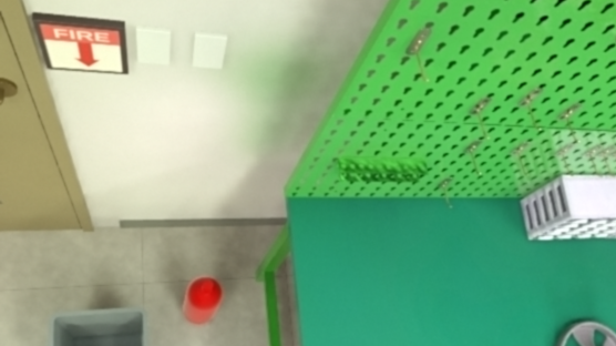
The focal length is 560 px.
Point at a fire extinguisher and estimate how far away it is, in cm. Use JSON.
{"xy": [202, 309], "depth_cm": 203.8}
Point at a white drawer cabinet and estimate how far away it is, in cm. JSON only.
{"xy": [547, 219], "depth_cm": 184.5}
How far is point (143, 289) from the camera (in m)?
2.288
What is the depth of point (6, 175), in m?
1.737
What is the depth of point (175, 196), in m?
2.104
